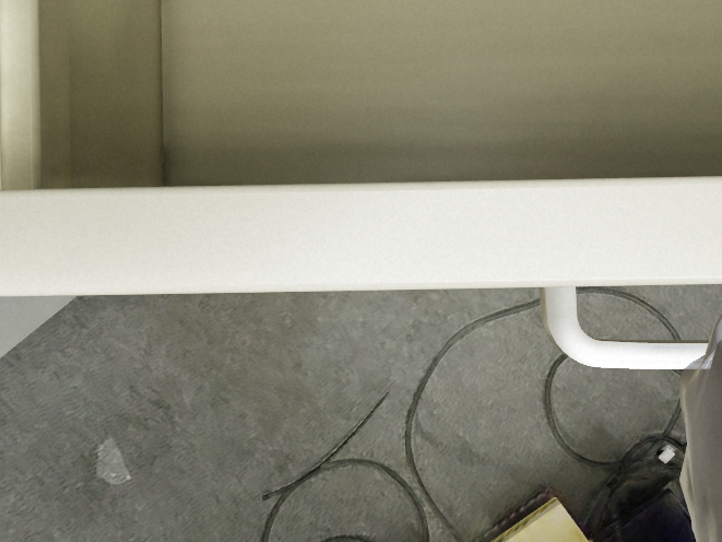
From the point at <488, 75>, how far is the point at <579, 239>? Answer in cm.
Around 29.9 centimetres.
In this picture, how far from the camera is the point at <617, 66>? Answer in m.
Around 0.406 metres.
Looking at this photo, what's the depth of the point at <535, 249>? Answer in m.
Around 0.114 metres.
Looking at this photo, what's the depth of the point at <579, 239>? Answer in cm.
Around 11.4 centimetres.
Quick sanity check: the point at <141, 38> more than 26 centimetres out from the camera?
Yes.
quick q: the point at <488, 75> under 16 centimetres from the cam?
No.
